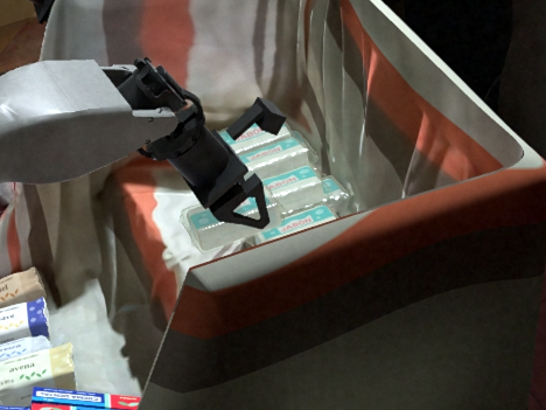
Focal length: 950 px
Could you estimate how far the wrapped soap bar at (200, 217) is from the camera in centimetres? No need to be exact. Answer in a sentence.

The estimated depth of the wrapped soap bar at (200, 217) from the camera is 114 centimeters.

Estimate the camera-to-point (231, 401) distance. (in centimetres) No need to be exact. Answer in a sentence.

Point (231, 401) is at a depth of 82 centimeters.

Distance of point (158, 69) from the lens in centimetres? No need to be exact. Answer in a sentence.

Point (158, 69) is at a depth of 102 centimeters.

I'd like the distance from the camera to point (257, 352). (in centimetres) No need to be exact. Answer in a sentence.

The range from the camera to point (257, 352) is 79 centimeters.

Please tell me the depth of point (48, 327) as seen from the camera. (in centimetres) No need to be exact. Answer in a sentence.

The depth of point (48, 327) is 132 centimeters.

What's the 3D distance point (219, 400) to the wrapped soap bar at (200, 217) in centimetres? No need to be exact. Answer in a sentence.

The Euclidean distance from point (219, 400) to the wrapped soap bar at (200, 217) measures 37 centimeters.

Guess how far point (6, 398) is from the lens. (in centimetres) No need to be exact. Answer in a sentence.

The distance from the camera to point (6, 398) is 121 centimeters.

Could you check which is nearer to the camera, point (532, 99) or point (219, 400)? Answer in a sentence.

Comparing point (532, 99) and point (219, 400), the smaller distance from the camera belongs to point (219, 400).

